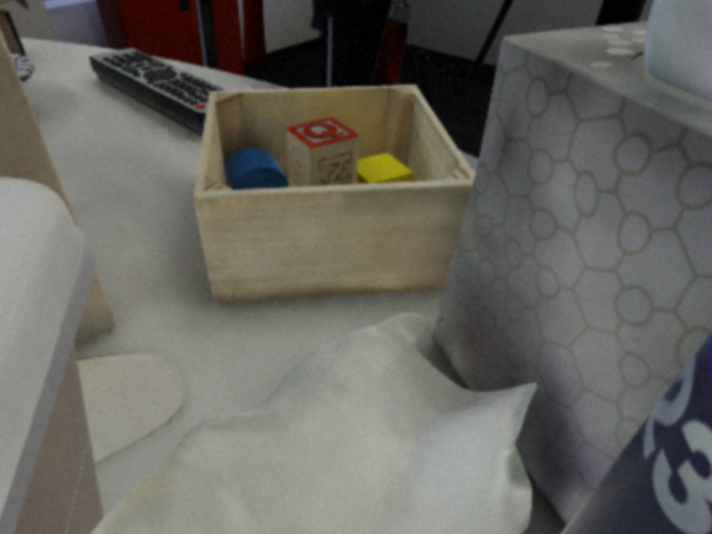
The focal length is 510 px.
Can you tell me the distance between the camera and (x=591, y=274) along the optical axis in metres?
0.15

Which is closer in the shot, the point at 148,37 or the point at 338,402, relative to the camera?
the point at 338,402

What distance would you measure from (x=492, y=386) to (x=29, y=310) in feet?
0.56

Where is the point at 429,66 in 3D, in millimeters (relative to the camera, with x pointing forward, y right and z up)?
(471, 60, 168)

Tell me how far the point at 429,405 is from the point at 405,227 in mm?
112

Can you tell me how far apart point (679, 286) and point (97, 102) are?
0.50 m

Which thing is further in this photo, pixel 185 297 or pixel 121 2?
pixel 121 2

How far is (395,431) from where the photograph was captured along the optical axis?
14.5 cm

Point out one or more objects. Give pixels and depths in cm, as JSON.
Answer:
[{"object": "remote control", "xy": [145, 75], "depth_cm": 46.7}]

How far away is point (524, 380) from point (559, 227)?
5.9 cm

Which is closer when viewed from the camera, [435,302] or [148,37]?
[435,302]

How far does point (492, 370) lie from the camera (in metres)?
0.20

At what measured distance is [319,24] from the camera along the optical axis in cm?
45.0

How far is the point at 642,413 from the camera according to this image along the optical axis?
5.57 inches

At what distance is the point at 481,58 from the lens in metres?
0.45

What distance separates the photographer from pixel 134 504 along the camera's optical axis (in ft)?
0.23

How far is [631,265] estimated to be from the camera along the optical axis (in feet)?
0.46

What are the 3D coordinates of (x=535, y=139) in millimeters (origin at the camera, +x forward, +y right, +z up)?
(165, 53, 37)
